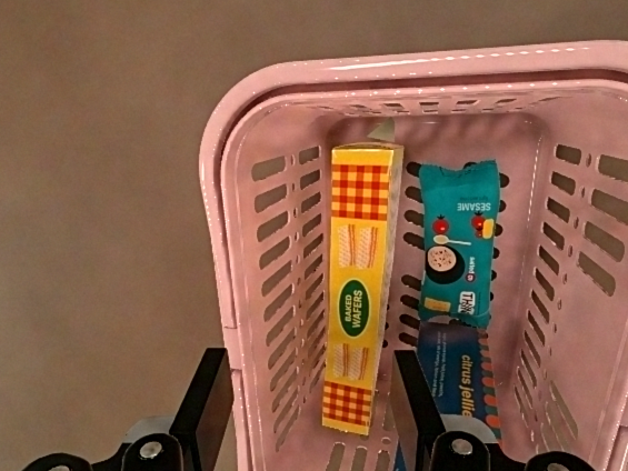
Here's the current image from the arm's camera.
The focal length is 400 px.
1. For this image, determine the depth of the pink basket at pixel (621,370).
0.166 metres
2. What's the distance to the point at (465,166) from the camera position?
0.299 metres
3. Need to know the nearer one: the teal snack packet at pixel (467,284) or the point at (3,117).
the teal snack packet at pixel (467,284)
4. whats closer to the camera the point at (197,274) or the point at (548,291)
the point at (548,291)
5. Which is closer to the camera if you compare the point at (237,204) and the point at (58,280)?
the point at (237,204)
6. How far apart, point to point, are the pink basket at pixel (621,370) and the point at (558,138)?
0.149 metres
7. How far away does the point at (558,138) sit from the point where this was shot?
0.253 metres
